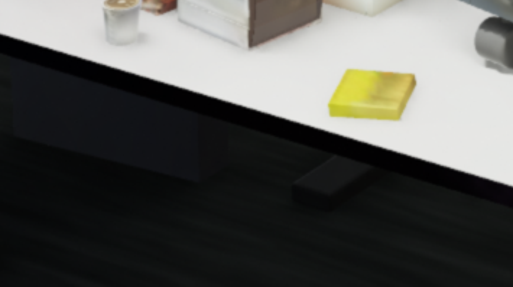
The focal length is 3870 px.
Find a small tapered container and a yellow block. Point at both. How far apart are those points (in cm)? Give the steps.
Small tapered container: at (116, 31), depth ≈ 429.5 cm
Yellow block: at (389, 104), depth ≈ 409.8 cm
Gap in the image plane ≈ 29.2 cm
Depth gap = 429.5 − 409.8 = 19.7 cm
Straight-line distance = √(gap in the image plane² + depth gap²) = √(29.2² + 19.7²) = 35.2 cm
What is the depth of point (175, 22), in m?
4.354
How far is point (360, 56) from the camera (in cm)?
424.2
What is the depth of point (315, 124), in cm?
409.3
